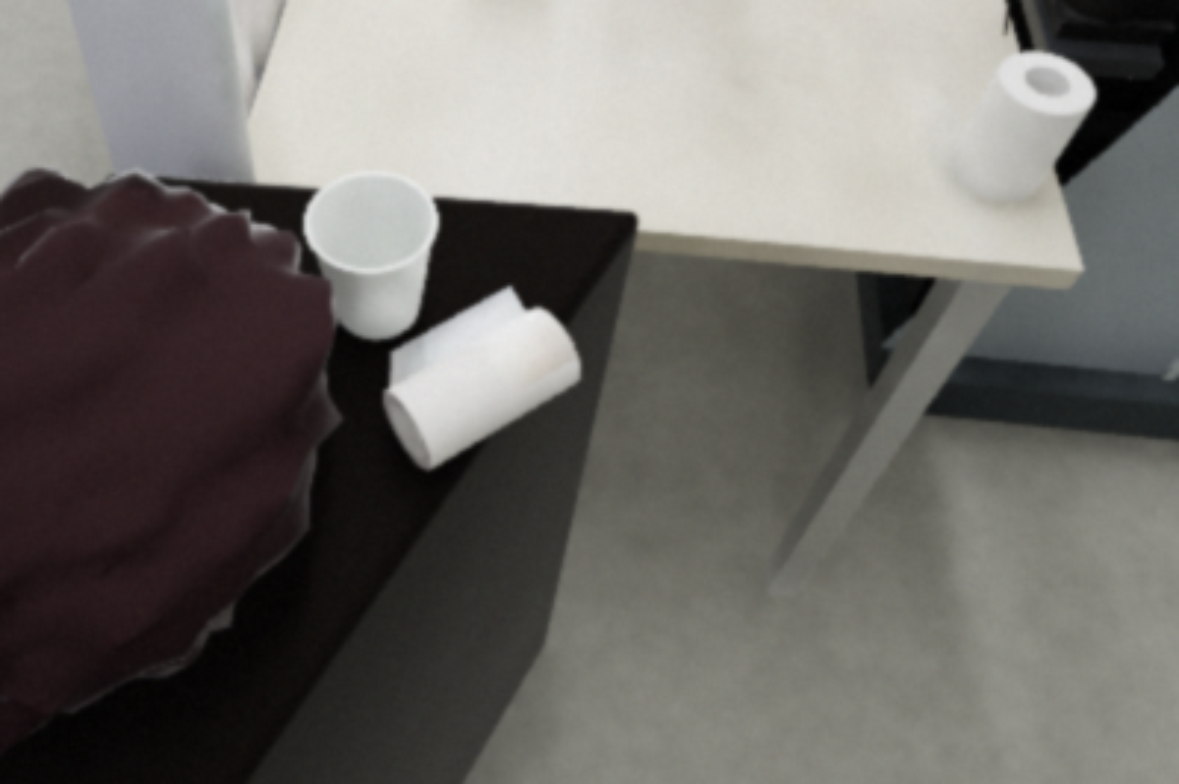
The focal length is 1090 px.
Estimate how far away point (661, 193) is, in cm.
89.1
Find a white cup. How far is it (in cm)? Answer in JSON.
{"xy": [387, 249], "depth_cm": 67.9}
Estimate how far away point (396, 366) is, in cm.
65.2
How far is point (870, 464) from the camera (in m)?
1.17
